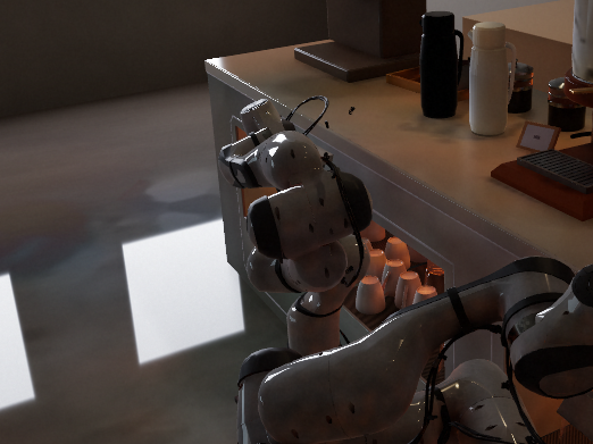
### What is the true length of the white flask at (492,83), not its size in pixels? Answer in feet. Leave out the unit.
0.8

### Tell me how wide the black flask at (434,48) is. Answer in feet. Leave out the unit.
0.4

### Roughly how long would you say the black flask at (434,48) is? Answer in feet. Leave out the unit.
0.8

### How broad is the white flask at (492,83)? Answer in feet. Leave out the unit.
0.3

### Given the black flask at (434,48) and the drip tray at (558,161), return the one farther from the camera.
black flask

